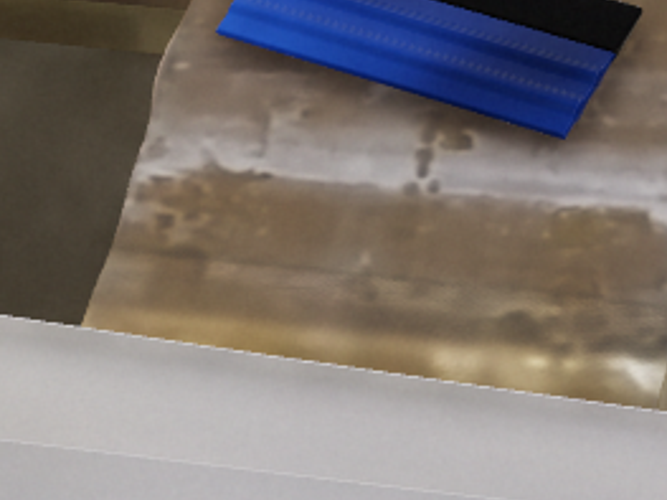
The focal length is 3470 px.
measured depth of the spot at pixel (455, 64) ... 84.1 centimetres
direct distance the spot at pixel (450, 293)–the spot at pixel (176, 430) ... 7.7 centimetres
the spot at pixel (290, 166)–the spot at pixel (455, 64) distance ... 4.7 centimetres
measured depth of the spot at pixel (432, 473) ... 75.7 centimetres
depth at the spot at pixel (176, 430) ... 76.8 centimetres
